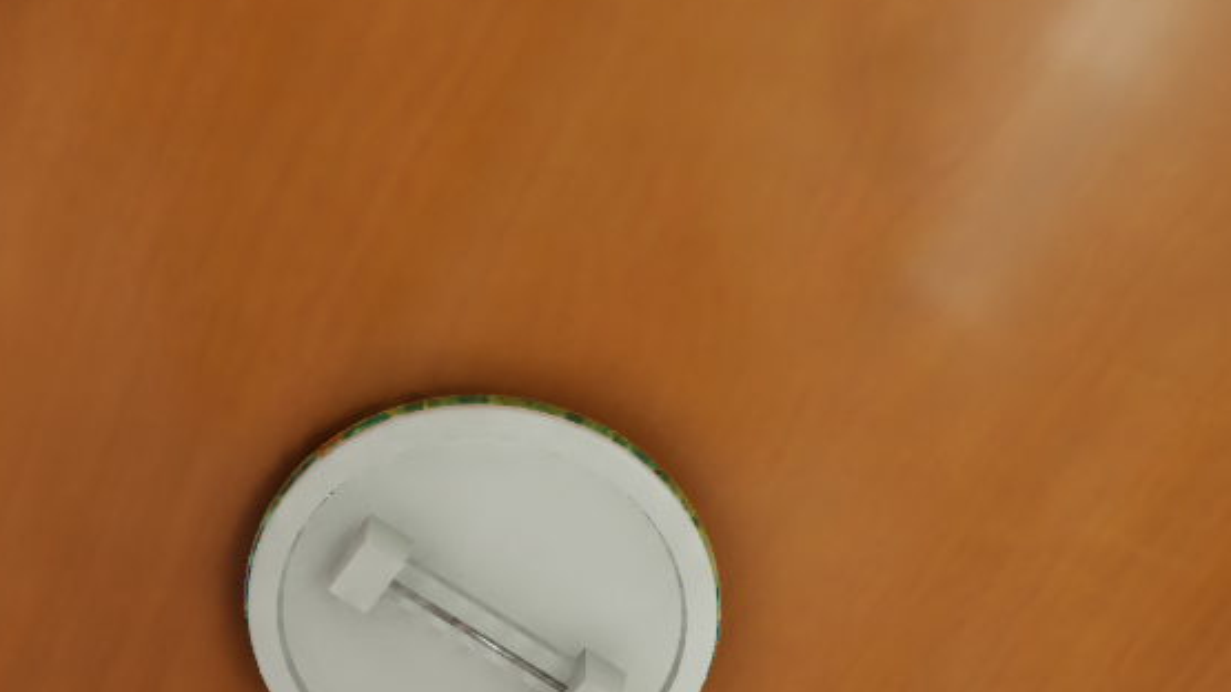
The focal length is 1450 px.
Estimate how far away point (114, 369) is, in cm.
12.9
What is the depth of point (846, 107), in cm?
11.8
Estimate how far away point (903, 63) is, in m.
0.116
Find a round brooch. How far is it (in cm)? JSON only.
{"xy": [595, 586], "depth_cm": 13.0}
